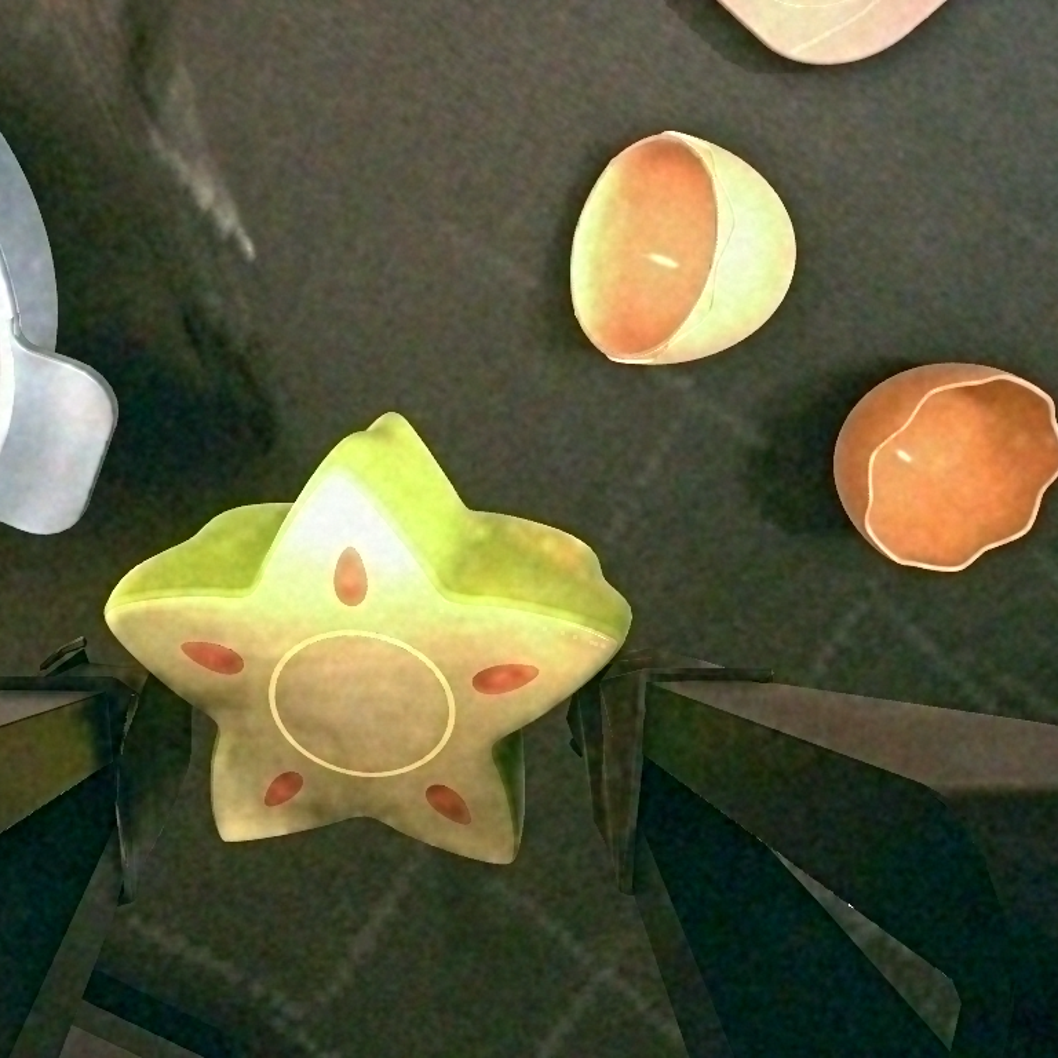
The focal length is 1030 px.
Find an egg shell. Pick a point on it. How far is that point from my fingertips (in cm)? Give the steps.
Where the fingertips would meet: at (379, 668), depth ≈ 12.9 cm
Egg shell: at (701, 223), depth ≈ 21.5 cm
Ahead = object depth - fingertip depth = 21.5 - 12.9 = 8.6 cm
Right of the fingertips ≈ 6.6 cm
Down from the fingertips ≈ -8.1 cm
Distance = √(ahead² + right² + down²) = √(8.6² + 6.6² + (-8.1)²) = 13.5 cm
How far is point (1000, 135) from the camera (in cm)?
20.4
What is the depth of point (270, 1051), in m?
0.375
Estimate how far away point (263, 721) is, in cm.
10.4
